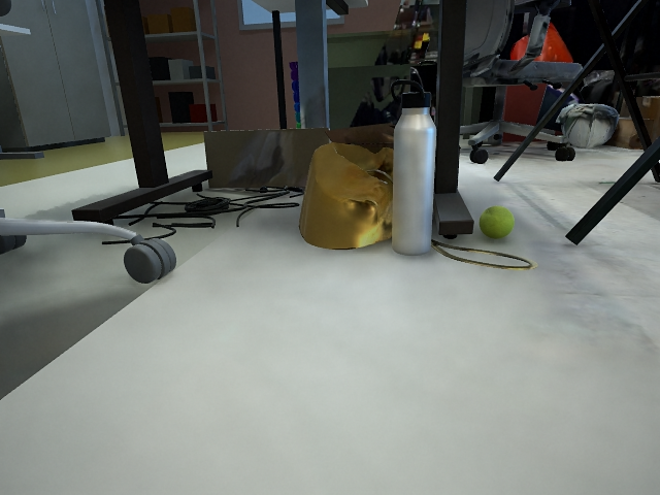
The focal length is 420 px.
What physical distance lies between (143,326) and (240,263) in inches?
9.29

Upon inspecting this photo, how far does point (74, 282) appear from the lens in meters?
0.706

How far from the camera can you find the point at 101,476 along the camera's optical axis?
32.9 cm

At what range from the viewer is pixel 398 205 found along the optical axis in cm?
74.5

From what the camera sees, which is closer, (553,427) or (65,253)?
(553,427)

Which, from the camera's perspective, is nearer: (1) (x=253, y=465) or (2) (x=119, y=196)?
(1) (x=253, y=465)

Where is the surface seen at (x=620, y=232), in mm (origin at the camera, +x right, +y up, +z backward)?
(585, 30, -856)

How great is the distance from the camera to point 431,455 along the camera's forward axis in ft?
1.109

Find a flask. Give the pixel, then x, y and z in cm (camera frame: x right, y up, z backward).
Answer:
[413,120], at (13.5, 20.8, -69.3)

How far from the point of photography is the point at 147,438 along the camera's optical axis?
365 mm

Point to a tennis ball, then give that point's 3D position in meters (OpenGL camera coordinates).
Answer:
(494, 216), at (0.314, 0.060, -0.810)

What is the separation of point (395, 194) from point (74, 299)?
1.768 feet

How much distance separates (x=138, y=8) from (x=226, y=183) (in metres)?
0.555

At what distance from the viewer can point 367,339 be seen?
504mm

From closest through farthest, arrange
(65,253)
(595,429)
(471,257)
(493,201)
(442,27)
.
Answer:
(595,429)
(471,257)
(65,253)
(442,27)
(493,201)

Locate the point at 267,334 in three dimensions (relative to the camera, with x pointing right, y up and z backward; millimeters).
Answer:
(-77, -107, -524)

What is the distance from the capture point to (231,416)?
0.388 metres

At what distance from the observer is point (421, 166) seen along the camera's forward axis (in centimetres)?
70.9

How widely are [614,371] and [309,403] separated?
0.309 meters
